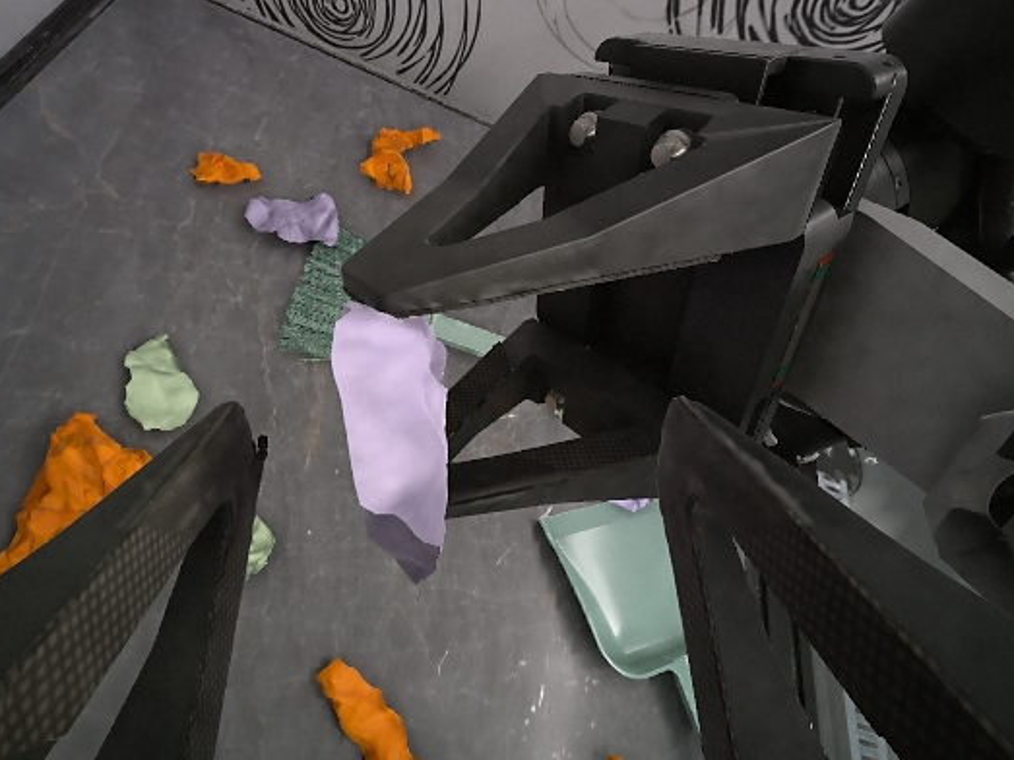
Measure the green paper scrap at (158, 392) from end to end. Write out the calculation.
Actual size ≈ 6.1 cm
Edges: (135, 350), (176, 426)
Size in the image = √((176 − 135)² + (426 − 350)²) = 86 px
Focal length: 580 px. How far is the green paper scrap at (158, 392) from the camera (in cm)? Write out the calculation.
Depth = focal length × actual size / size in the image = 580 × 6.1 / 86 = 41.1 cm
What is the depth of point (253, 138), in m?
0.53
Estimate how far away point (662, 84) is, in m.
0.12
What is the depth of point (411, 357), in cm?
8.2
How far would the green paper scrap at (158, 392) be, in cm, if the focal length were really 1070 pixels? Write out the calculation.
Depth = focal length × actual size / size in the image = 1070 × 6.1 / 86 = 75.9 cm
